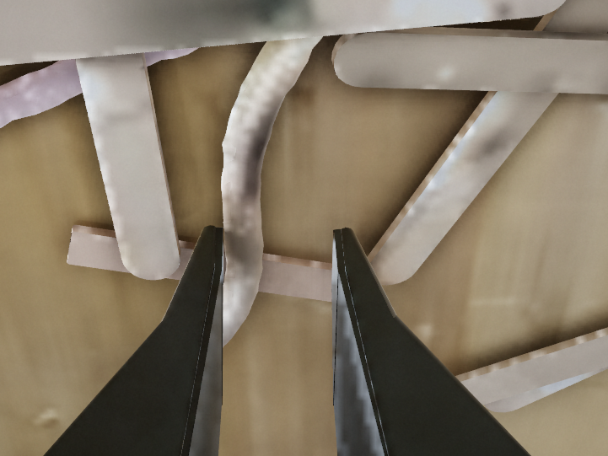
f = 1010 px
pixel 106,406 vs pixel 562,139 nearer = pixel 106,406
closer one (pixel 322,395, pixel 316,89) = pixel 316,89
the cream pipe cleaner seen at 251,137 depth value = 146 mm
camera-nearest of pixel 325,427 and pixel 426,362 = pixel 426,362
